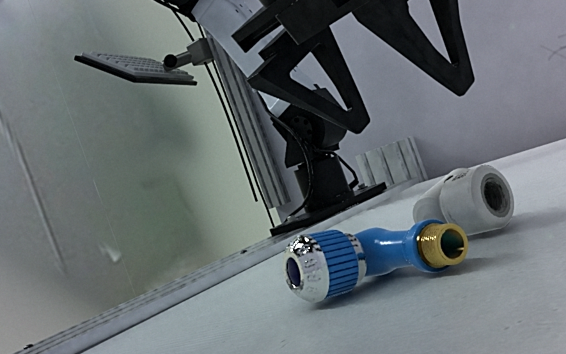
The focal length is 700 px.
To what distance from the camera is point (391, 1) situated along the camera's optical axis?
0.33m

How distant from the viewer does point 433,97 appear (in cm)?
102.2

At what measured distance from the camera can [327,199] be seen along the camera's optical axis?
2.951 feet

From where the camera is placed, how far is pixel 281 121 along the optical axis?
2.929ft

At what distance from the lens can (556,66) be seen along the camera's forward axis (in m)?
0.91

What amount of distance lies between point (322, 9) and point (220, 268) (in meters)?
0.39

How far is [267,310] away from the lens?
43.9 centimetres

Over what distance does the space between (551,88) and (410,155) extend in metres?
0.21

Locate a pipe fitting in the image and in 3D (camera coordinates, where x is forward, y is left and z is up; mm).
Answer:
(469, 189), at (416, -110, -7)

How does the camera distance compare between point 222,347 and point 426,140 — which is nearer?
point 222,347

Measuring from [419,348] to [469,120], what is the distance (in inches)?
30.90

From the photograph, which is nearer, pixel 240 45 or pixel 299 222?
pixel 240 45

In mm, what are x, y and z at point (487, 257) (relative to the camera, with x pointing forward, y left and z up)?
(366, -106, -42)

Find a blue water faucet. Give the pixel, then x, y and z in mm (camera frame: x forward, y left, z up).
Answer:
(316, 266), at (379, -18, -48)

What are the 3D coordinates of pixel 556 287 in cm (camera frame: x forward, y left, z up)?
(26.9, -10.4, -4.2)

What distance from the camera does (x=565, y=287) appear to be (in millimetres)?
265

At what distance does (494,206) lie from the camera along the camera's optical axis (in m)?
0.43

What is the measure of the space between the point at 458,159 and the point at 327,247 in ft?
2.23

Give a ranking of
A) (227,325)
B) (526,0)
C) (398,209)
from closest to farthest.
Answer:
(227,325) → (398,209) → (526,0)
